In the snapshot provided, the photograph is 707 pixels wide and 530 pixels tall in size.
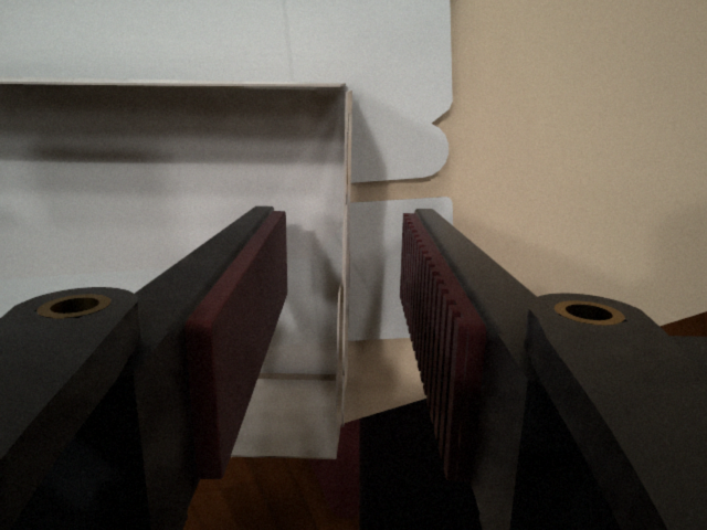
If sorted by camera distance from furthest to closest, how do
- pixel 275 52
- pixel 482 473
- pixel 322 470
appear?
pixel 322 470, pixel 275 52, pixel 482 473

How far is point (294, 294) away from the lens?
15.2cm

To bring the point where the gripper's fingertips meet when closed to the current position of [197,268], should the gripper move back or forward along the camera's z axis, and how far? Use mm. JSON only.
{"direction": "back", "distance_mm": 51}

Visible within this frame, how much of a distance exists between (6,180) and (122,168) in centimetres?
3.3

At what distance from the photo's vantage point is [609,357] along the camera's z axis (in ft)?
0.129

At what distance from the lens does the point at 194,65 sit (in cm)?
13.6

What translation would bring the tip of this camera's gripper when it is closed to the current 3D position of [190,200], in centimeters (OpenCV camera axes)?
(-4.3, -1.6, 1.9)

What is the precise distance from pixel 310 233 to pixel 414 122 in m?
0.041

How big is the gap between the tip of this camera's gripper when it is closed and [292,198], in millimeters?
29

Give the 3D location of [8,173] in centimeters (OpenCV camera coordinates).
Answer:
(-9.5, -2.5, 14.3)

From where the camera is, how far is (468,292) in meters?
0.069

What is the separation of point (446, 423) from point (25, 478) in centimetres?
5.0

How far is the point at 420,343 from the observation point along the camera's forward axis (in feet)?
0.301

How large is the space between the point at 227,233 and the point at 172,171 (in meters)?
0.056

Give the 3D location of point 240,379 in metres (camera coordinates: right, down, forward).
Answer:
(-0.016, 0.016, 0.075)

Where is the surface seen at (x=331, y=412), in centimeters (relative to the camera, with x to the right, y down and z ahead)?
(-0.6, 3.9, 14.0)

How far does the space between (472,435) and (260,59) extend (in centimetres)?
11.0

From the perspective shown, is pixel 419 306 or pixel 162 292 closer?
pixel 162 292

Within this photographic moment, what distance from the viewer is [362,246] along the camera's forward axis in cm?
14.8

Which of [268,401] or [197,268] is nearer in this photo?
[197,268]

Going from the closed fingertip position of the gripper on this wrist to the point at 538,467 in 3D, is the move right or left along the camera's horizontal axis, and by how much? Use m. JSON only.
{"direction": "right", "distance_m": 0.019}

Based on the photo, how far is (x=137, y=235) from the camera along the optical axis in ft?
0.486

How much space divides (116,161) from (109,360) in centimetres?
11.6

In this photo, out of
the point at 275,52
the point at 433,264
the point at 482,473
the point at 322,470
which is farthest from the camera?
the point at 322,470

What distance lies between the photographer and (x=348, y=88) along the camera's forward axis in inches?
5.37

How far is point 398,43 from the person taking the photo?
13.3cm
